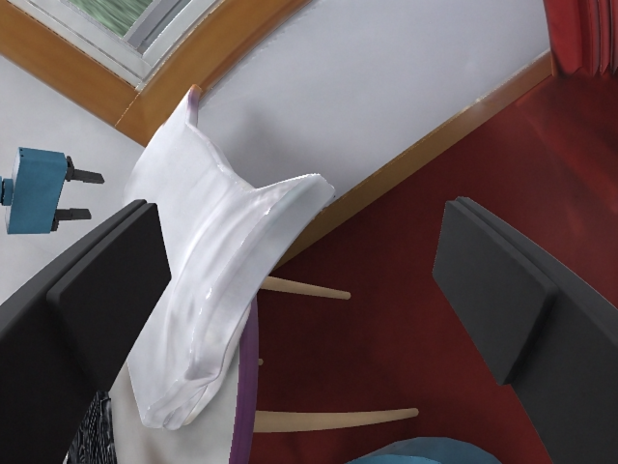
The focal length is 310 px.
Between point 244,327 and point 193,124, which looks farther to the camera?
point 193,124

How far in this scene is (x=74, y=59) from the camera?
1.699ft

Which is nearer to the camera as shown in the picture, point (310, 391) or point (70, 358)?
point (70, 358)

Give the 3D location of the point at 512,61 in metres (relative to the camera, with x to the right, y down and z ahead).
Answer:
(0.713, -0.598, 0.830)

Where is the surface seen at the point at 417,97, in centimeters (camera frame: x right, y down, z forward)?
(34.1, -42.3, 88.7)

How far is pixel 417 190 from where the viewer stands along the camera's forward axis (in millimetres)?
1086

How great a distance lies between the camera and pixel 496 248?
0.169 feet

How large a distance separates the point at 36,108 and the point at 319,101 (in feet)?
2.622

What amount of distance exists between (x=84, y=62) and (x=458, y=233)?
835 mm

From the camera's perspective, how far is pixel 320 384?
100.8 cm

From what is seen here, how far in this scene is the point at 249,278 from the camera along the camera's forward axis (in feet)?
0.606

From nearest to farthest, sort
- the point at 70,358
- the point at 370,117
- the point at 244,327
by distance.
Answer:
the point at 70,358, the point at 244,327, the point at 370,117

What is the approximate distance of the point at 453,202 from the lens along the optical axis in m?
0.072

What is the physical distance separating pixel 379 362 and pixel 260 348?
53.3 centimetres

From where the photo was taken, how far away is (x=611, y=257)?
586 millimetres

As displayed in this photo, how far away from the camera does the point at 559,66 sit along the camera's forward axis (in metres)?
0.784

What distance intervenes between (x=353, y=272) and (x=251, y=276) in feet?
3.154
